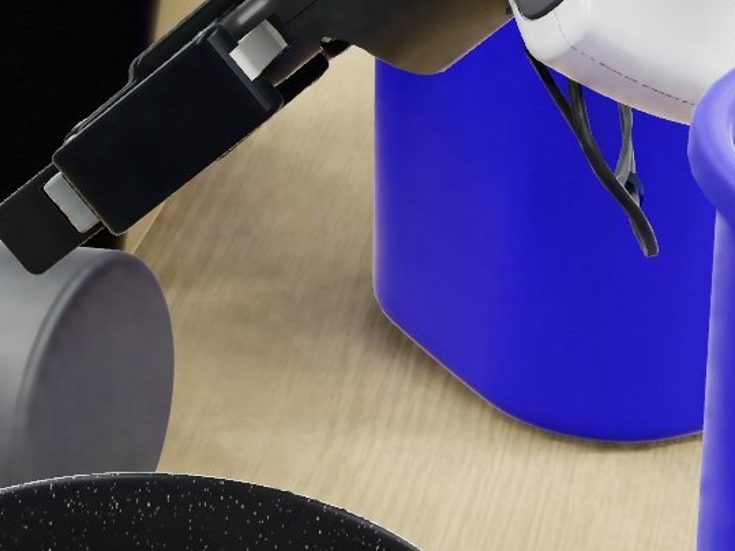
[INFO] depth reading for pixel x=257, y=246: 123.8 cm
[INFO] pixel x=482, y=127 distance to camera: 110.5 cm
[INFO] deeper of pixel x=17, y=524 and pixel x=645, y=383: pixel x=645, y=383
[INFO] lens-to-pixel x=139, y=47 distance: 115.5 cm
